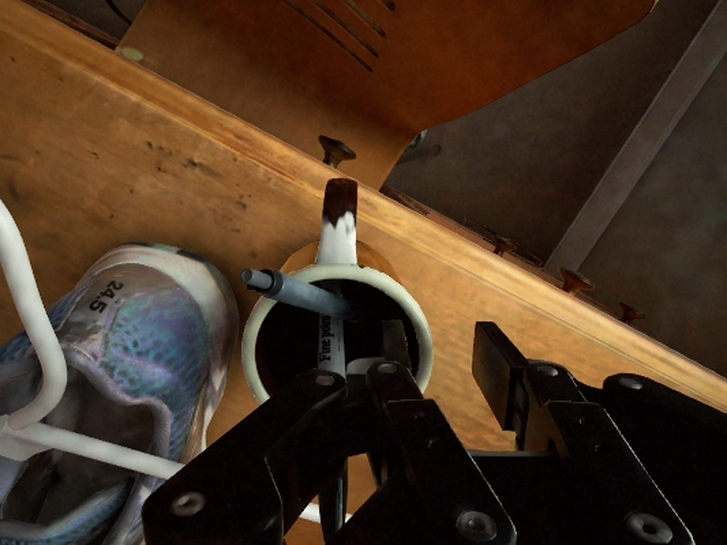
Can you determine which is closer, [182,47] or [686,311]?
[182,47]

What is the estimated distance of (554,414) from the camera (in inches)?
3.93

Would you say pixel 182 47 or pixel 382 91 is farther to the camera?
pixel 182 47

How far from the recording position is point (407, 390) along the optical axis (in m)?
0.113

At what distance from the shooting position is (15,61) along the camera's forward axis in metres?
0.219

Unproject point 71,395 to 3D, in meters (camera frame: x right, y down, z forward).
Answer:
(-0.153, 0.065, 0.233)

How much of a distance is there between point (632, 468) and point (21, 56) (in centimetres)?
29.2

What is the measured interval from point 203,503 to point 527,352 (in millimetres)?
233

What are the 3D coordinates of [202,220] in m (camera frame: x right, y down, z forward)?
(-0.088, -0.028, 0.245)

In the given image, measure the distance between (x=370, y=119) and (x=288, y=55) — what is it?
11.8 cm

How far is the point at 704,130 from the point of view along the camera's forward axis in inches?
31.26

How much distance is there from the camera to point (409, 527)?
0.076m

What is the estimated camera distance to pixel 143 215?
242 millimetres

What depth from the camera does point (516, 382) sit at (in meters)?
0.134

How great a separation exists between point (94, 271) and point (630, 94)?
3.433ft

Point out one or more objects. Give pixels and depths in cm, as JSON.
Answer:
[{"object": "pen", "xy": [311, 301], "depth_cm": 15.8}, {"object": "white clothes hanger", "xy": [7, 432], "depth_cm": 15.9}]

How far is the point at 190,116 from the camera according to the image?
0.234m

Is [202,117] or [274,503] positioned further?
[202,117]
